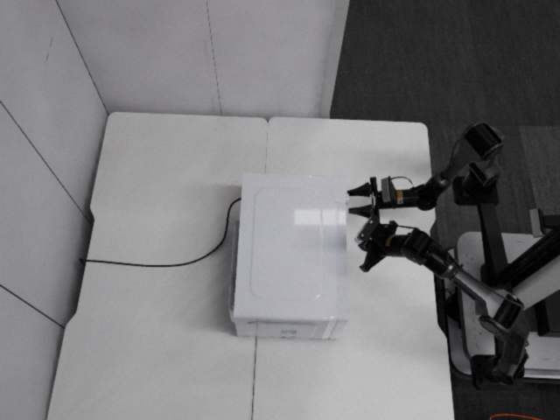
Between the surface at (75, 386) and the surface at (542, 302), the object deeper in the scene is the surface at (542, 302).
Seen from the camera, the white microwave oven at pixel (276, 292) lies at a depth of 1.5 metres.
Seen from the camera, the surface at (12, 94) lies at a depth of 1.4 metres.
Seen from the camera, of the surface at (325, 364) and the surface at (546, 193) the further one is the surface at (546, 193).
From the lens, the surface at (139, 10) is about 1.6 metres away.
